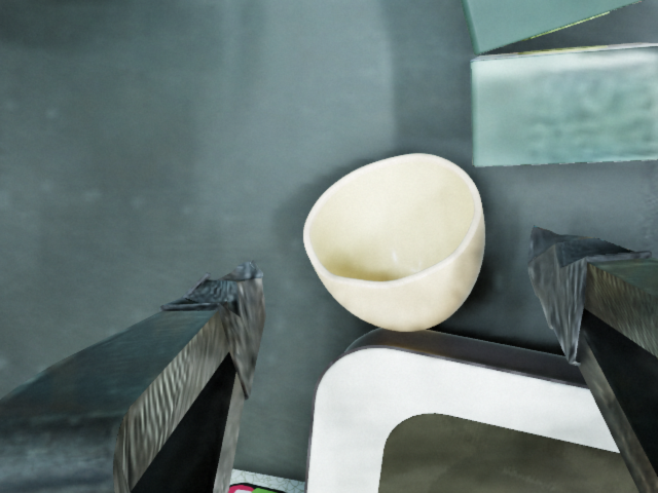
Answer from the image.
I want the one farther from the camera, the teal-green block at (593,100) or pixel (461,119). Answer: Pixel (461,119).
I want the one farther from the camera, pixel (577,118) or pixel (142,144). Answer: Pixel (142,144).
I want the one farther from the camera, pixel (230,297) or pixel (257,457). Answer: Pixel (257,457).
What's the depth to pixel (329,484) (metres)? Answer: 0.175 m.
Tell me the distance from the viewpoint to pixel (397,14). Give it in metres. Answer: 0.168 m.
